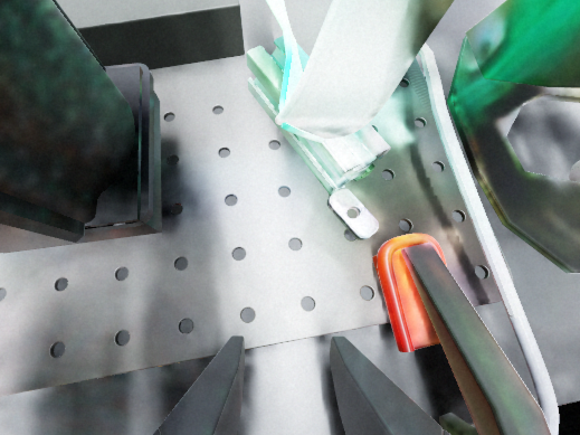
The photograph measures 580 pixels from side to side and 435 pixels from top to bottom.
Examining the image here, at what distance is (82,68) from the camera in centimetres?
6.1

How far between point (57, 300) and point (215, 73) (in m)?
0.132

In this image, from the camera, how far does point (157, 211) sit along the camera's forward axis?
0.097 m

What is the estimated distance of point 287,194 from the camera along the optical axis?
13.0 centimetres

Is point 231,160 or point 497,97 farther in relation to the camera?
point 497,97

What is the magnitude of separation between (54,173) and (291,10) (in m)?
0.161

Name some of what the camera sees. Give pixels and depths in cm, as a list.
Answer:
- flat metal plate (364, 220): 12.3 cm

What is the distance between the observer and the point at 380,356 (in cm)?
12.7

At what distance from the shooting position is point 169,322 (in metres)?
0.109

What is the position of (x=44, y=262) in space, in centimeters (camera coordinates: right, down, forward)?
(-10.9, 1.9, 11.0)

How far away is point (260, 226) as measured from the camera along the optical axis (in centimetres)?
12.3

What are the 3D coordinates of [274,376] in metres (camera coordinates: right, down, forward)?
(-0.009, 0.067, 0.120)

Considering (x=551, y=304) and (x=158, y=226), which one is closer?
(x=158, y=226)

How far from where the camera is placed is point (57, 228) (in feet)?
0.220

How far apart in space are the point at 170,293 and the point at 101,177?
57mm

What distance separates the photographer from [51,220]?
6.5cm

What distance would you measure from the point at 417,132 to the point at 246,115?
0.088 metres
